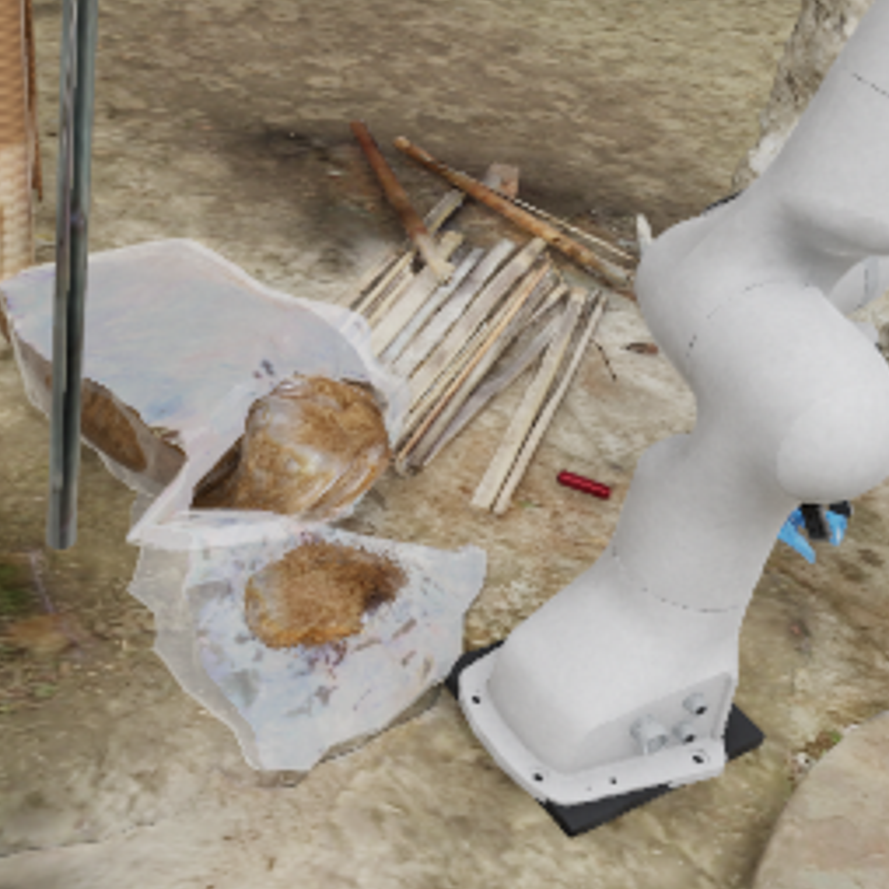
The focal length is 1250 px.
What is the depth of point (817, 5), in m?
1.454
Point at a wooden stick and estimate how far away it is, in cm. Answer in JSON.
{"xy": [376, 155], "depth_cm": 184.1}
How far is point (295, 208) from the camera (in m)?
1.708
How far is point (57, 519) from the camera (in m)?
1.063
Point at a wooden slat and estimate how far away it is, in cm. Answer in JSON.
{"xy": [449, 320], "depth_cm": 149.4}
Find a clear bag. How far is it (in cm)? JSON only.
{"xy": [365, 680], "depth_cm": 94.0}
